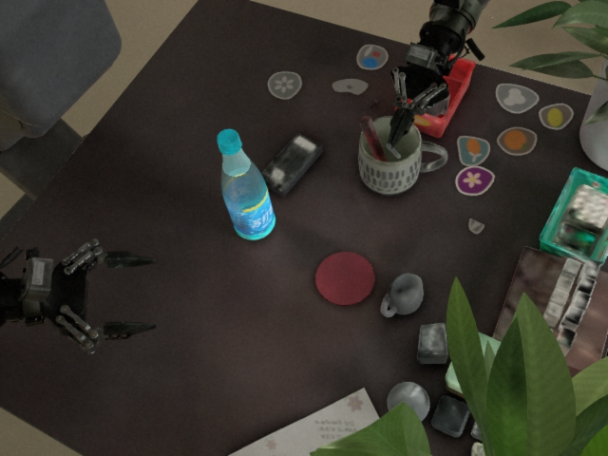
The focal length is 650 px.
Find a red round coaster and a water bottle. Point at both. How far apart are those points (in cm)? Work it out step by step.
Red round coaster: at (353, 276), depth ~ 99.3 cm
Water bottle: at (242, 189), depth ~ 92.8 cm
Gap across the image ~ 20.9 cm
Depth gap = 99.3 - 92.8 = 6.5 cm
Distance = sqrt(gap across the image**2 + depth gap**2) = sqrt(20.9**2 + 6.5**2) = 21.9 cm
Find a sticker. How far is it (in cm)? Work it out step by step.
Position in the image: (507, 141)
Edge pixels: (497, 141), (536, 141)
Size in the image = 536 - 497 = 39 px
Physical size ~ 6.5 cm
Distance from the camera = focal length * physical size / size in the image = 650 * 6.5 / 39 = 108.3 cm
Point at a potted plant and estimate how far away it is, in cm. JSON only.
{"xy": [562, 64], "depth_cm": 91.0}
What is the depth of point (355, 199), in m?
1.07
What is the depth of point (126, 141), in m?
1.18
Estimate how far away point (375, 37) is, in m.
1.25
